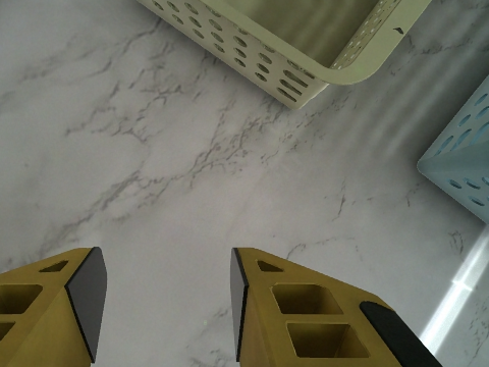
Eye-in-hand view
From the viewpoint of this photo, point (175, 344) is 23.7 centimeters away.
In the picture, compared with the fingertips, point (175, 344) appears lower.
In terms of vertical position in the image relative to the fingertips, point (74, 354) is further down.
